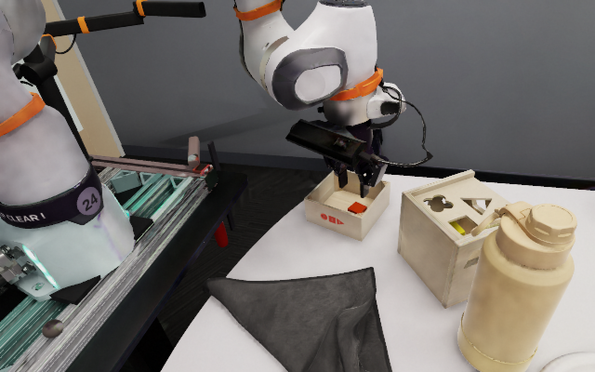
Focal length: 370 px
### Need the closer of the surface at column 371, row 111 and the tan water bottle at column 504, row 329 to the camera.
The tan water bottle at column 504, row 329

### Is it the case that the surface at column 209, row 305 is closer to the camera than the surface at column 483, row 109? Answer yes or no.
Yes

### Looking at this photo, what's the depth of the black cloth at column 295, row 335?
56.0 cm

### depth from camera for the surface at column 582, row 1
140.9 cm

